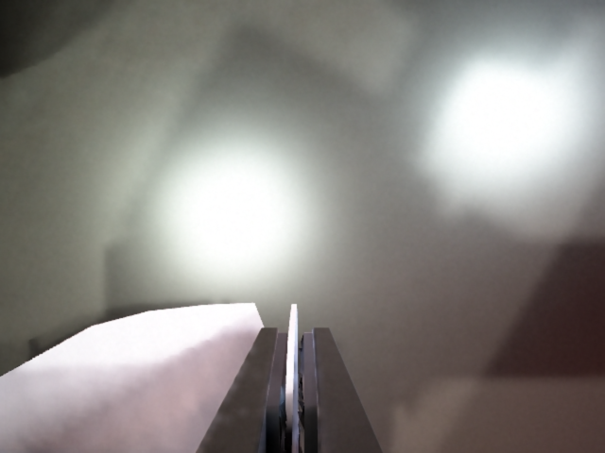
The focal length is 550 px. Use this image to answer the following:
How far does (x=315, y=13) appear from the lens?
0.183m

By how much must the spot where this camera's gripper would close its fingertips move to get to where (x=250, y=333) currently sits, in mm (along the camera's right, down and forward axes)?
(-12, -8, 19)

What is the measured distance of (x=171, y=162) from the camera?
186 mm

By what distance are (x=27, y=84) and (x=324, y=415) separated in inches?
6.29

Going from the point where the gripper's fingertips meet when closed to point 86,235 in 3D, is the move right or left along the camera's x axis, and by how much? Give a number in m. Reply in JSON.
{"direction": "left", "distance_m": 0.071}

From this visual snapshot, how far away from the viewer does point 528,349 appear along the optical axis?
19.1 centimetres

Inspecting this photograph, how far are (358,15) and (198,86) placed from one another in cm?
5.8

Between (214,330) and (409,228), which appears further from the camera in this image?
(409,228)

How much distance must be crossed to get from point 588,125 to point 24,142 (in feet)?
0.622

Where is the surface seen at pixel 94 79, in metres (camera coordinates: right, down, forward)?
(-0.069, -0.049, 0.184)

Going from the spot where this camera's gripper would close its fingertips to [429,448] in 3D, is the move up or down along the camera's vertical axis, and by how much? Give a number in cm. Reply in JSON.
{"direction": "down", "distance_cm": 4.2}

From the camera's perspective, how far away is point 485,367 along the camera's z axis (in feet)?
0.627

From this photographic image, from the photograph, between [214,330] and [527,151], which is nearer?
[214,330]

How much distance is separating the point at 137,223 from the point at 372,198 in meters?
0.080

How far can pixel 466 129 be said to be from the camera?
0.186 meters

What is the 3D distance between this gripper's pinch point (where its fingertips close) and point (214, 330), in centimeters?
2.7

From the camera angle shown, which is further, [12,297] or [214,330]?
[12,297]

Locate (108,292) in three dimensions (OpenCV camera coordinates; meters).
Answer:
(-0.066, 0.022, 0.188)

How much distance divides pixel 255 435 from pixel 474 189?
138 millimetres

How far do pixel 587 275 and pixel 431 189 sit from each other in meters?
0.062

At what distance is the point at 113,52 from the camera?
0.183m

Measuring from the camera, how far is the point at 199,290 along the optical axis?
0.188m

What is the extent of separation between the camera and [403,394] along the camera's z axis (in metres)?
0.191

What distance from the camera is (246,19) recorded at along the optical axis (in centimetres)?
18.3

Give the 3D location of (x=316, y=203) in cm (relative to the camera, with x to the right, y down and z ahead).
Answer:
(0.5, -0.8, 18.7)
